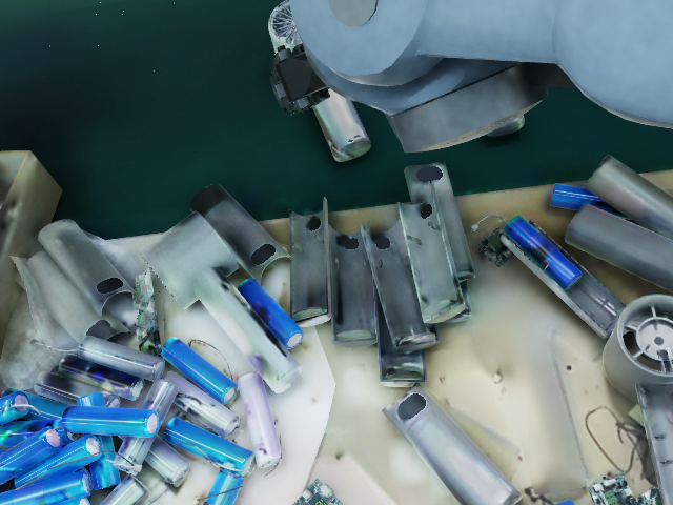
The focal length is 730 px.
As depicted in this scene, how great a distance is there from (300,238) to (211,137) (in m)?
0.146

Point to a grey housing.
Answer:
[348,312]

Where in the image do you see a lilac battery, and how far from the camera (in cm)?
(257, 429), 49.9 cm

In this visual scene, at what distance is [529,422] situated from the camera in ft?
1.628

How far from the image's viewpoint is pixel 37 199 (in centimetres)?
61.1

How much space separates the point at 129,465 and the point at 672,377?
0.348 m

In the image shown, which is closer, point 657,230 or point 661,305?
point 661,305

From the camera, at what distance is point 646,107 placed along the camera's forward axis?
7.78 inches

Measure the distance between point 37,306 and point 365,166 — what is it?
0.285 m

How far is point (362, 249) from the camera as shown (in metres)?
0.575

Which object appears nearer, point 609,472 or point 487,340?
point 609,472

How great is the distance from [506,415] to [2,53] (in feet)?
2.015

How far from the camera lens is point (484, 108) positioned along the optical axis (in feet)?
0.824

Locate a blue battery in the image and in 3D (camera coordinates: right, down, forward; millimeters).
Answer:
(518, 230), at (134, -16, 540)

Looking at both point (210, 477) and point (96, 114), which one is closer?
point (210, 477)

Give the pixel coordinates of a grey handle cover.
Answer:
[415, 421]

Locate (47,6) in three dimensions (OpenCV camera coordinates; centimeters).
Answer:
(-30.8, -26.2, 78.3)

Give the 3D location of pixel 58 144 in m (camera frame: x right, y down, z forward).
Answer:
(-0.259, -0.101, 0.685)

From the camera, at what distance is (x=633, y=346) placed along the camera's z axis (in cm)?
51.2

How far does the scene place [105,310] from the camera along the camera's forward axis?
56.9cm

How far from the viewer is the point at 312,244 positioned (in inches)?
22.95
